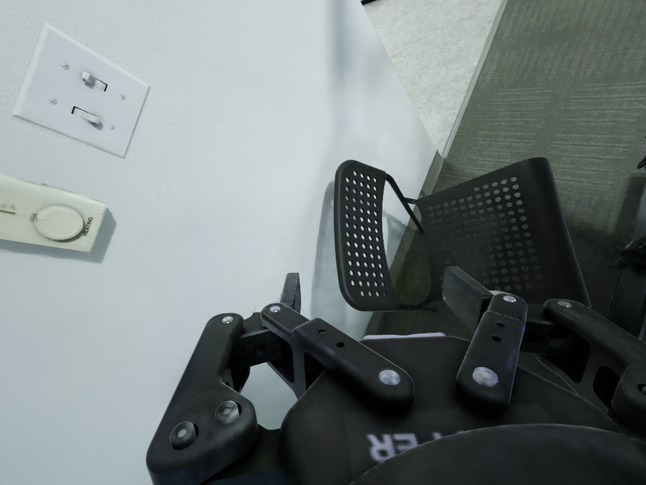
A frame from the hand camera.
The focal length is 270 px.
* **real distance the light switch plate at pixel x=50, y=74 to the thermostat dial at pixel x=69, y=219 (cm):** 17.5
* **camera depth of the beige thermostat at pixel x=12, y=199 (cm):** 30.7
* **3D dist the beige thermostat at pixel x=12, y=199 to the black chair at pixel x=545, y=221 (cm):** 99.1
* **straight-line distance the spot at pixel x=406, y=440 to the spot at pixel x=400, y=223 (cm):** 115.9
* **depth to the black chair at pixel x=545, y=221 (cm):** 67.3
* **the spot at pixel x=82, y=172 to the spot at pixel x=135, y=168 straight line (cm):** 6.5
